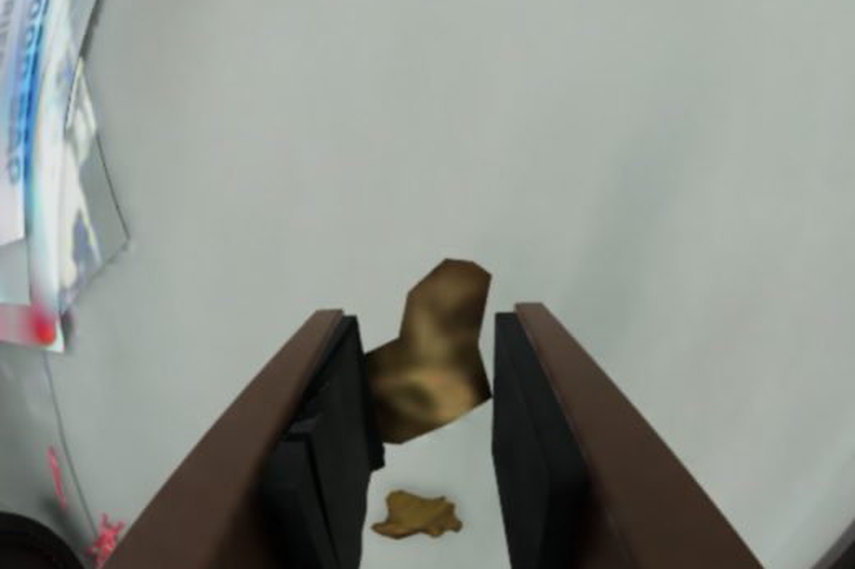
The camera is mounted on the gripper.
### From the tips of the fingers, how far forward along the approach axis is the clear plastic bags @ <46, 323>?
Approx. 11.2 cm.

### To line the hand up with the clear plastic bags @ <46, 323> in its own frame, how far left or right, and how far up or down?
22.4 cm left and 3.1 cm down.

